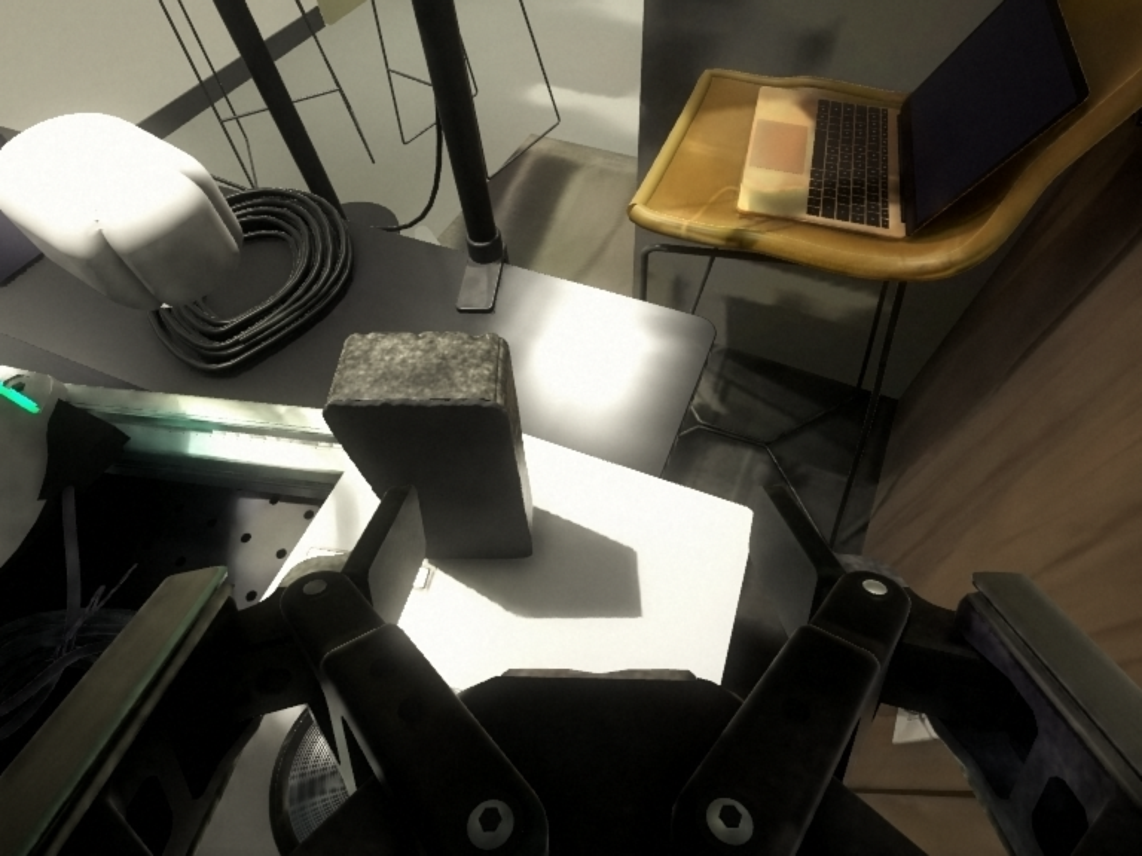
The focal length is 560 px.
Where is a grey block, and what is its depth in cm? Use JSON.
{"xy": [481, 497], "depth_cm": 20.1}
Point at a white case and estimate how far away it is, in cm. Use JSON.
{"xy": [112, 229], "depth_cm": 35.1}
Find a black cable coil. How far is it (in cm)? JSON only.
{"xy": [269, 317], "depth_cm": 40.5}
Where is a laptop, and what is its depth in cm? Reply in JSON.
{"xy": [1031, 89], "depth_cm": 61.6}
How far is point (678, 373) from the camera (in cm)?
38.3
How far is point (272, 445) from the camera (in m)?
0.306
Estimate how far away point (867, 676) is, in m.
0.077
